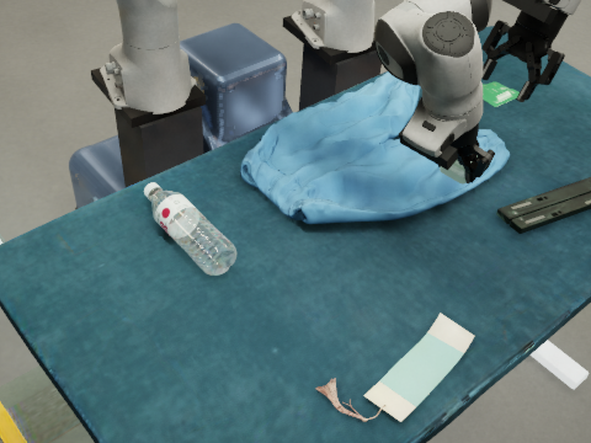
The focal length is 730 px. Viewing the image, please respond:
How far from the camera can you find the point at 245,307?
1.167 m

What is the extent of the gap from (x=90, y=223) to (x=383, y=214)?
0.515 m

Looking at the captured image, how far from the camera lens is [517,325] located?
3.838 feet

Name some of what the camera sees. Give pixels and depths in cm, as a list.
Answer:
- clear plastic bottle (211, 257): 116.5 cm
- pale green bookmark (419, 359): 110.9 cm
- folded stand (544, 213): 134.5 cm

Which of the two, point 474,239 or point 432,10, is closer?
point 432,10

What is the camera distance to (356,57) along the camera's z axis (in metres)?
1.738

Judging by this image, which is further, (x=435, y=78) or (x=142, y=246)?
(x=142, y=246)

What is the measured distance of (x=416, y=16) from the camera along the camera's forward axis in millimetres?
1002

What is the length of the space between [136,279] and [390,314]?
1.372 ft

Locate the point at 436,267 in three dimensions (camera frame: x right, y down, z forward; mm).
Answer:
(243, 80, 1252)

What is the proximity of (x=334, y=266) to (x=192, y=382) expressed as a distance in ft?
1.055

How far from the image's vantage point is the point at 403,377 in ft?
3.556

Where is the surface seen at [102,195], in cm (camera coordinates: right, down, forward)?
(-49.4, -6.8, 188.0)

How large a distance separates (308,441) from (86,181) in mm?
1156

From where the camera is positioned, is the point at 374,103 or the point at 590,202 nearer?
the point at 590,202

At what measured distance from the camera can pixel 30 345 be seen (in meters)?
1.095

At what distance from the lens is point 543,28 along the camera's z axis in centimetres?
122.9

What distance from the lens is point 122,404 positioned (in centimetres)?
102.9
